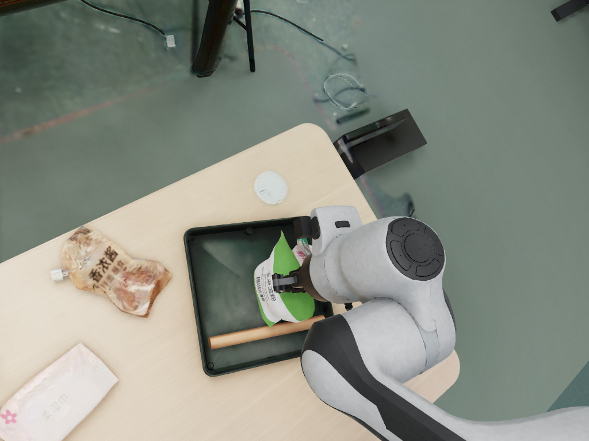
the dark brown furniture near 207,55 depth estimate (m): 1.7
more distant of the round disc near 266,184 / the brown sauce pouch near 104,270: round disc
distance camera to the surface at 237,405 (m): 0.9
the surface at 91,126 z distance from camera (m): 1.7
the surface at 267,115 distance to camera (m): 1.9
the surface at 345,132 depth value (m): 2.1
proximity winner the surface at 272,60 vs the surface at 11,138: surface at 11,138
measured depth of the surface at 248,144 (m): 1.9
